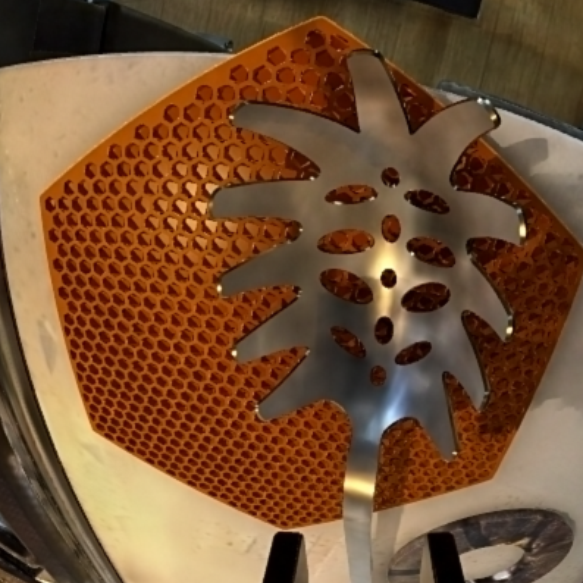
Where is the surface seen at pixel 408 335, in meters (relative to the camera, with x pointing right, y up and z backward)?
(0.031, -0.012, -0.105)

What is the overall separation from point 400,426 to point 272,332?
0.201 ft

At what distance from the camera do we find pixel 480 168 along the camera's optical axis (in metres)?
0.09

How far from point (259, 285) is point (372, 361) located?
0.131 ft

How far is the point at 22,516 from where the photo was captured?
15.5cm

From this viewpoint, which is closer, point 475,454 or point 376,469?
point 376,469

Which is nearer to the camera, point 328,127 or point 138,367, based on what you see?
point 328,127

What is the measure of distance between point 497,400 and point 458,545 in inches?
4.00

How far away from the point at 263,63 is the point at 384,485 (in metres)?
0.15

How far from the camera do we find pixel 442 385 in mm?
92

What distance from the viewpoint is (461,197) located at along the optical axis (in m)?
0.08

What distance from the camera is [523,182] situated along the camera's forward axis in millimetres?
90

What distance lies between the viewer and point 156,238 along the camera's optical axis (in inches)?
4.48

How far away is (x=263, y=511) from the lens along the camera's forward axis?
0.16 m

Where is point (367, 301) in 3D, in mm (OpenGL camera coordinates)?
(21, -3, -109)

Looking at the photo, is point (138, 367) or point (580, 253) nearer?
point (580, 253)

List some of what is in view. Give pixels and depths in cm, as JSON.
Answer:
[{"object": "spaghetti server", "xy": [485, 212], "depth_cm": 6.7}]

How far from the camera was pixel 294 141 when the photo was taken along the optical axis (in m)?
0.08
